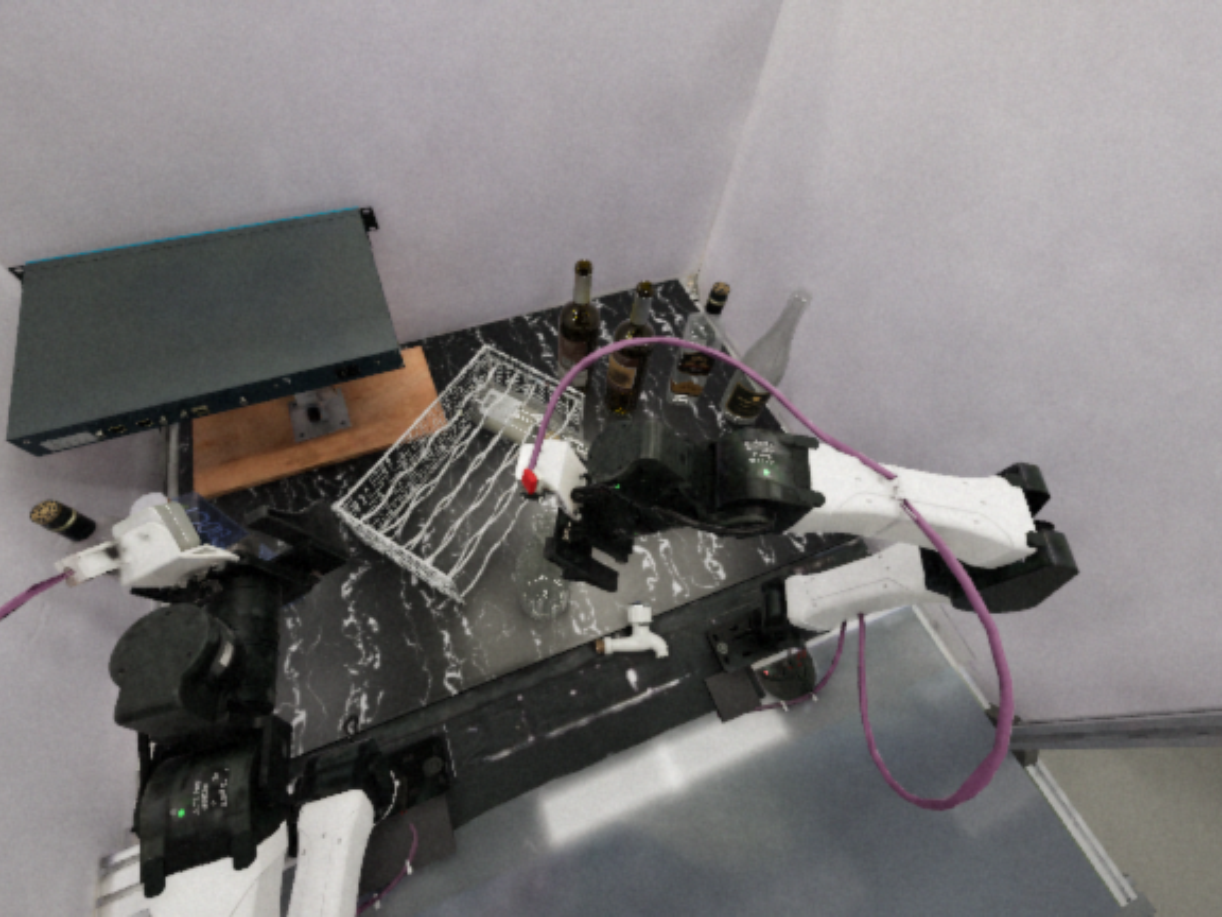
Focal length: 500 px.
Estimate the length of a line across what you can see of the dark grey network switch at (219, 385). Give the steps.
Actual size ≈ 40.6 cm
Endpoints: (194, 233), (236, 489)
Size in the image = √((236 − 194)² + (489 − 233)²) = 259 px
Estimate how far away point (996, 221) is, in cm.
53.5
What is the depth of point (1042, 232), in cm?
49.8
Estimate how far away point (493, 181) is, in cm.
84.3
